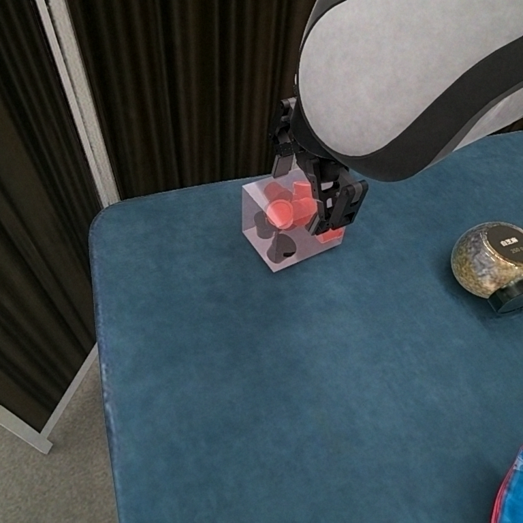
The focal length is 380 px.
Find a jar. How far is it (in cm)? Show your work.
Position in the image: (486, 264)
Edges: (486, 222), (486, 298)
Apparent size = 298 - 222 = 76 px
Real size ~ 9.4 cm
Distance = focal length * real size / apparent size = 380 * 9.4 / 76 = 47.0 cm
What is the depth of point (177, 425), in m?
0.374
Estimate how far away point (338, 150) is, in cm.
19.3
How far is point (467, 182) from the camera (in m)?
0.639
